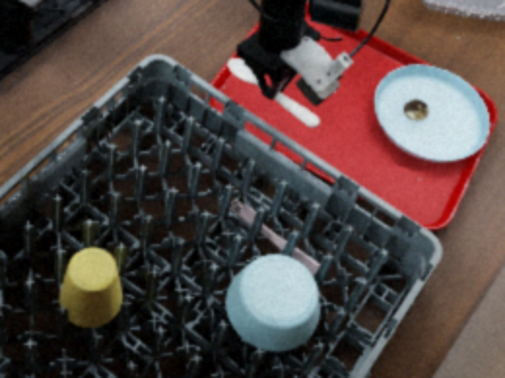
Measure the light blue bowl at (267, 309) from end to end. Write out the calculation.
Physical size ~ 11.6 cm
Edges: (241, 269), (308, 337)
Apparent size = sqrt((308 - 241)**2 + (337 - 269)**2) = 95 px
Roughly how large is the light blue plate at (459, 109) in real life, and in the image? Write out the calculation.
Physical size ~ 18.1 cm
Edges: (390, 73), (471, 154)
Apparent size = sqrt((471 - 390)**2 + (154 - 73)**2) = 115 px
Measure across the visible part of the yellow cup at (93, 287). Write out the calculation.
Physical size ~ 6.8 cm
Edges: (62, 287), (120, 287)
Apparent size = 120 - 62 = 58 px
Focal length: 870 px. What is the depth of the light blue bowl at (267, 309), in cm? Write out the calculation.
Distance = focal length * physical size / apparent size = 870 * 11.6 / 95 = 106.2 cm
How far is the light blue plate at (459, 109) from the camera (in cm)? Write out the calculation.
Distance = focal length * physical size / apparent size = 870 * 18.1 / 115 = 136.9 cm
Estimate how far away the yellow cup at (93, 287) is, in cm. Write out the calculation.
Distance = focal length * physical size / apparent size = 870 * 6.8 / 58 = 102.0 cm
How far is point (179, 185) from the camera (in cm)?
125.0
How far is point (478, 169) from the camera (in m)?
1.344
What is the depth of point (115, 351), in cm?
108.6
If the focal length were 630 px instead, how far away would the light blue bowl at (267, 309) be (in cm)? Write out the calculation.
Distance = focal length * physical size / apparent size = 630 * 11.6 / 95 = 76.9 cm
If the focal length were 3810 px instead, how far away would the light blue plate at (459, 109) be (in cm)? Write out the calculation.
Distance = focal length * physical size / apparent size = 3810 * 18.1 / 115 = 599.7 cm
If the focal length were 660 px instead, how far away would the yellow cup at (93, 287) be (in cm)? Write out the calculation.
Distance = focal length * physical size / apparent size = 660 * 6.8 / 58 = 77.4 cm
